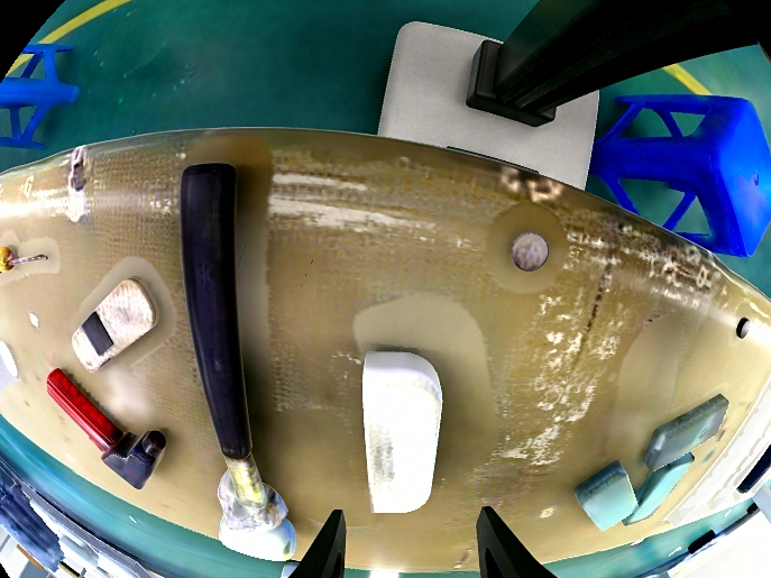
Operator: Tell me which of the blue stool at (x=716, y=167) and the small round disc sits nearer to the lens. Return JSON.
Robot: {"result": "small round disc"}
Operator: Could you estimate how far the pale blue sponge at (x=606, y=511) is from the camera? Report lengths in millimeters. Return JSON.
Robot: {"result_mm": 176}
Operator: How wide is the white rounded block at (x=398, y=379) from the gripper's point of view? Report lengths in millimeters. Return JSON.
Robot: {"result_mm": 30}
